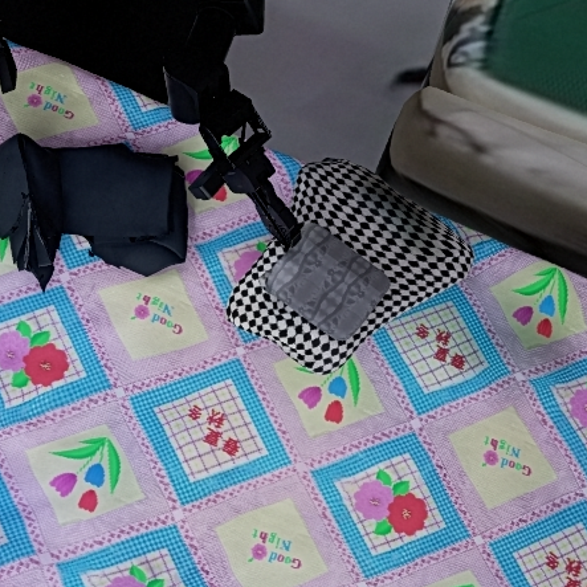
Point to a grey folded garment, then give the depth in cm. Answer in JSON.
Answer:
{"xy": [335, 301], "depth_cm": 204.2}

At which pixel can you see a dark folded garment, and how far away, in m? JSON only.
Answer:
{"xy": [36, 213], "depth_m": 2.107}

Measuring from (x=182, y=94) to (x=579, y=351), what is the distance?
93.1 centimetres

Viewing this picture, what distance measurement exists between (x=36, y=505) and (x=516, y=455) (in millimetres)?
886

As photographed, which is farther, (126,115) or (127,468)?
(126,115)

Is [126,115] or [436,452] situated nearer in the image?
[436,452]

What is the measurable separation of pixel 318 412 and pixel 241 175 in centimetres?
46.8

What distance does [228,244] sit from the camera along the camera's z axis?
222.1cm

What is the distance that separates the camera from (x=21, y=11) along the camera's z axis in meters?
2.72

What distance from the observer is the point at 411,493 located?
211.4 centimetres

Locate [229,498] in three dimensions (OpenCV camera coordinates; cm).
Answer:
(-11.3, 36.4, 204.6)

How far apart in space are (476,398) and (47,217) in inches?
34.24

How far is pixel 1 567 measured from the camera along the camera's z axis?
192.1 cm

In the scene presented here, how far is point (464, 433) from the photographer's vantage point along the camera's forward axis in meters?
2.18

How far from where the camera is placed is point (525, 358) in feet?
7.39

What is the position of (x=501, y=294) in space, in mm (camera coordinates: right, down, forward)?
(408, 3, 2303)

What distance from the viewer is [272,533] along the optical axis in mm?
2038

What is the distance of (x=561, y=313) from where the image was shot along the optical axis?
2.31 m
